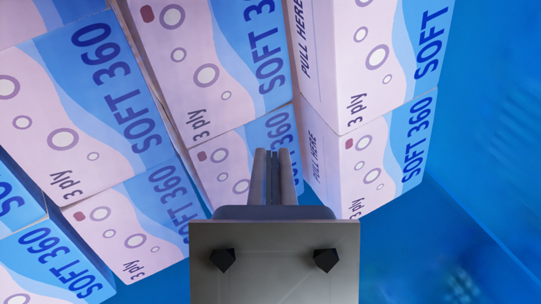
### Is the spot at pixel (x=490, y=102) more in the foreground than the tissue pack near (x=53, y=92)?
no

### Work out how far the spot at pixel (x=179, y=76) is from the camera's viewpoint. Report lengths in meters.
Roughly 0.297 m from the viewpoint.

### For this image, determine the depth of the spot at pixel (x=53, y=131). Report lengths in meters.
Approximately 0.279 m.

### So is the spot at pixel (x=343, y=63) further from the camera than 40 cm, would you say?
no

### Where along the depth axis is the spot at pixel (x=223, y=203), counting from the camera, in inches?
15.9 in or so.

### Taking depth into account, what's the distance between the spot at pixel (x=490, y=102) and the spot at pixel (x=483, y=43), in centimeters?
They're about 5.0 cm apart.

